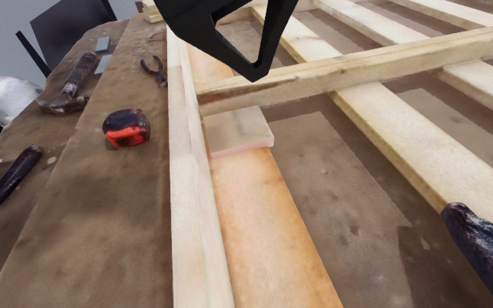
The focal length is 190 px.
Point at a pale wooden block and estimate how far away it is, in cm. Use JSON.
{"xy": [240, 128], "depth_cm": 25.1}
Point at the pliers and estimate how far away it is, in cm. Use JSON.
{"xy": [162, 78], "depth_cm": 42.1}
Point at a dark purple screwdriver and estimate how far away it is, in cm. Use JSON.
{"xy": [25, 163], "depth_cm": 31.0}
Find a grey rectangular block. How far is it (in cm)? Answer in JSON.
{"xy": [104, 41], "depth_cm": 62.2}
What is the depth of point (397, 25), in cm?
46.4
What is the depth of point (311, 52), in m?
0.397
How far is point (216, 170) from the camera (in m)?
0.227
